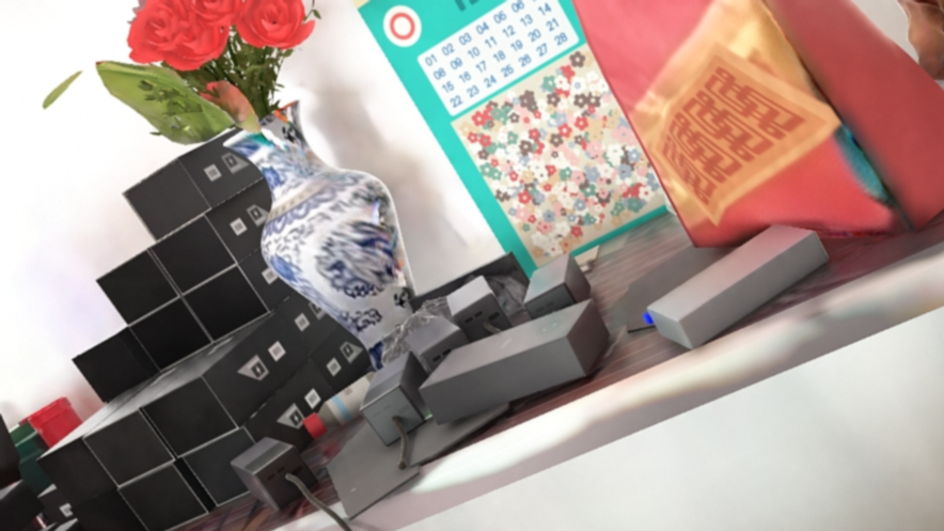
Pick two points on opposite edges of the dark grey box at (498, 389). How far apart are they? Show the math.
Real size ≈ 18.8 cm
Edges: (435, 423), (609, 332)
Size in the image = sqrt((609 - 435)^2 + (423 - 332)^2) = 196 px
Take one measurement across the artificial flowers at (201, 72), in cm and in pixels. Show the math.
Real size ≈ 21.1 cm
Edges: (98, 72), (278, 72)
Size in the image = 278 - 98 = 180 px
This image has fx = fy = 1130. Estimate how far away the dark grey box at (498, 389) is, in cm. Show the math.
Depth = focal length * real size / size in the image = 1130 * 18.8 / 196 = 108.4 cm
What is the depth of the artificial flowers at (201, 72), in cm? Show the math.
Depth = focal length * real size / size in the image = 1130 * 21.1 / 180 = 132.5 cm
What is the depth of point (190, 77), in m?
1.418
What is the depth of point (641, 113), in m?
1.060
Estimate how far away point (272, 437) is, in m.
1.316
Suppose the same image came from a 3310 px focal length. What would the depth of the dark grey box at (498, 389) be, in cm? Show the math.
Depth = focal length * real size / size in the image = 3310 * 18.8 / 196 = 317.5 cm
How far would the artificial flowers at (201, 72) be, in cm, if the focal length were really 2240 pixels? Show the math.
Depth = focal length * real size / size in the image = 2240 * 21.1 / 180 = 262.6 cm
